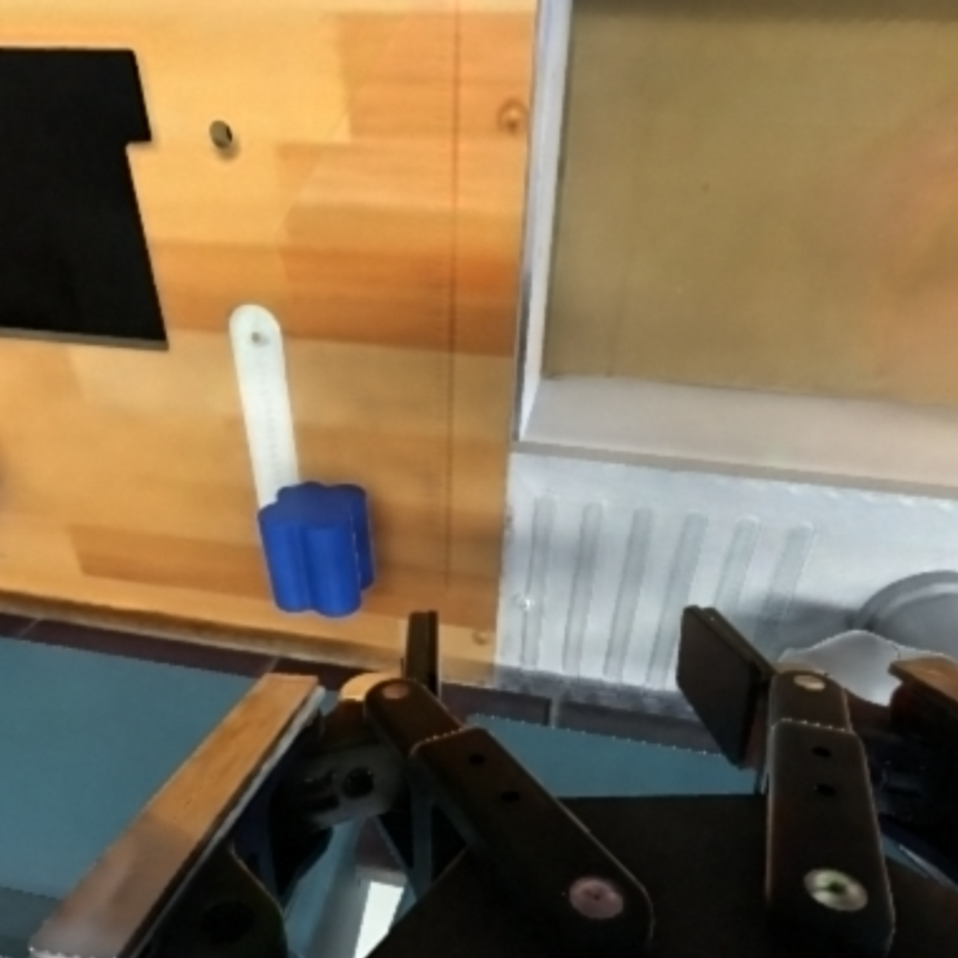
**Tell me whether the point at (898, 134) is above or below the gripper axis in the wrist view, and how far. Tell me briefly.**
Estimate: 0.136 m up.

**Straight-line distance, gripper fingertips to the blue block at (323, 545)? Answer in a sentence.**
Distance is 0.106 m.

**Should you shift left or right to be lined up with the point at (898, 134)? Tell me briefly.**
Easy: right.

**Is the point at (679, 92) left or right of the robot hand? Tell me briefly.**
From what I can see, right.

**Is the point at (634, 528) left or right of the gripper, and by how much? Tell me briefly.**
Best guess: 0.044 m to the right.

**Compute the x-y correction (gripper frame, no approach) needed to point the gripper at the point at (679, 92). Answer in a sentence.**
You'd move 0.058 m to the right and 0.152 m up.

